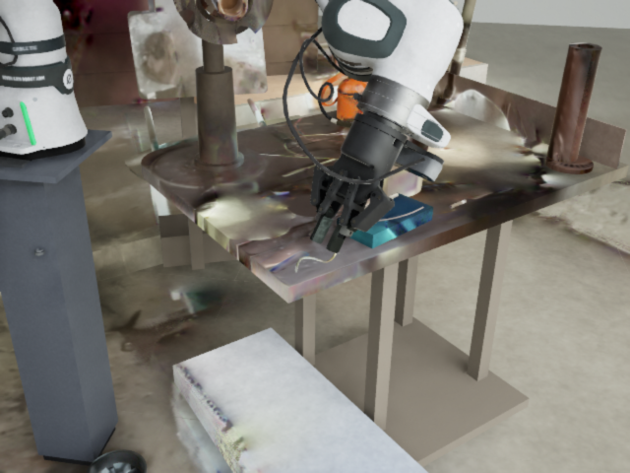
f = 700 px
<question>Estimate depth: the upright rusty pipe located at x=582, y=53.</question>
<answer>About 1.19 meters</answer>
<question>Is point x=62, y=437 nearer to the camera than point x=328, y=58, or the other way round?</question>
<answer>Point x=328, y=58</answer>
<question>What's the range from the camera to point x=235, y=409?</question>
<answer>About 1.51 meters</answer>
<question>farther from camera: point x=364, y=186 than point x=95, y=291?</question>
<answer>No</answer>
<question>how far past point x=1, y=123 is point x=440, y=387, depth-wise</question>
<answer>About 0.44 meters</answer>
